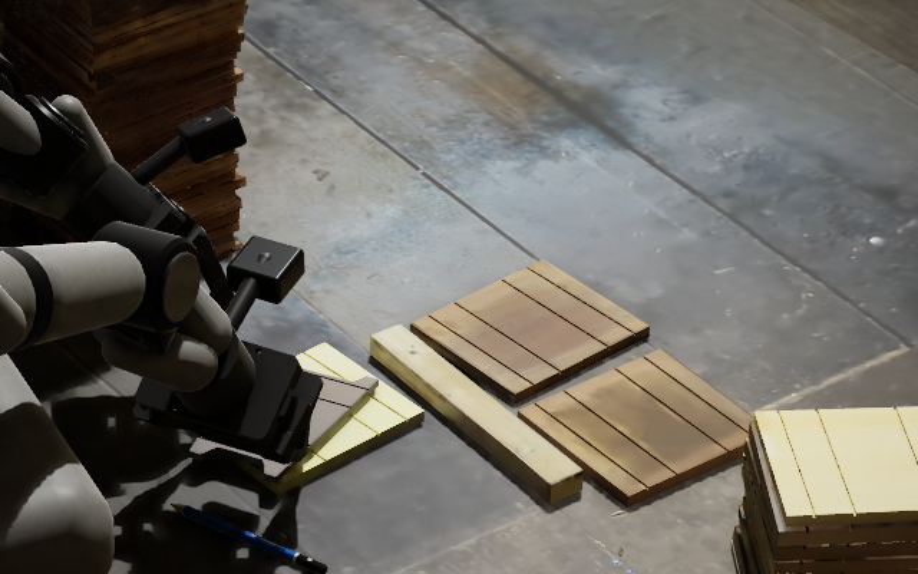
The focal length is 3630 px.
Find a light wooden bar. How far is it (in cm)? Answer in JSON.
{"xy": [395, 355], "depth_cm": 267.3}
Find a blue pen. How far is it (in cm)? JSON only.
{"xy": [297, 560], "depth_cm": 248.5}
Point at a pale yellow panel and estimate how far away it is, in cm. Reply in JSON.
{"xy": [380, 421], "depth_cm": 261.5}
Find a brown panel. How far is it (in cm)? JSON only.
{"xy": [519, 323], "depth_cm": 272.4}
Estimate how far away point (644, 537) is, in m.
2.525
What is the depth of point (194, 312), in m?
2.422
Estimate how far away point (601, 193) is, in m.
2.898
